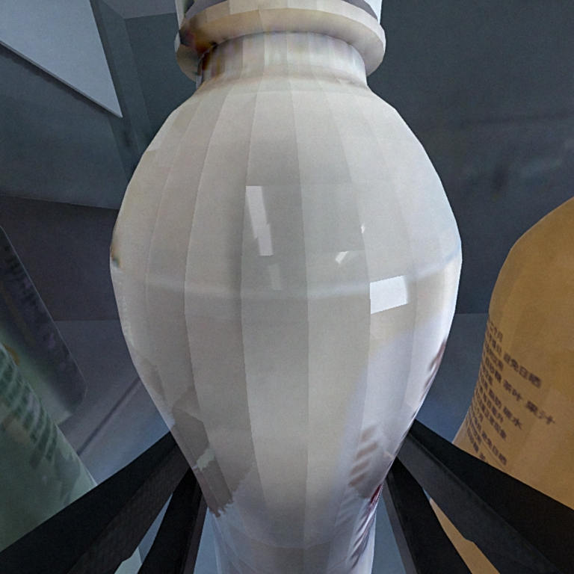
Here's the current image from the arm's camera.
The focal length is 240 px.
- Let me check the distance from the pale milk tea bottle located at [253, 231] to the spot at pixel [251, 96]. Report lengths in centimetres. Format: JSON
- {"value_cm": 1.6}
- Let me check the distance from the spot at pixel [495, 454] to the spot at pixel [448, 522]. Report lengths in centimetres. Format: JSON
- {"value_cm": 5.8}
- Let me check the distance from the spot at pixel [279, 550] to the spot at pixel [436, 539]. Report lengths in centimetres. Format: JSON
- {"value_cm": 4.4}
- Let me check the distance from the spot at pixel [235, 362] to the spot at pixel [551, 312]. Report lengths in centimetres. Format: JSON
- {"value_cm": 8.3}
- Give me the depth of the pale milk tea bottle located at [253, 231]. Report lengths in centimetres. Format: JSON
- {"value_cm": 2.3}
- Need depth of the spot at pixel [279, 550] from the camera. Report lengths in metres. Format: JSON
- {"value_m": 0.050}
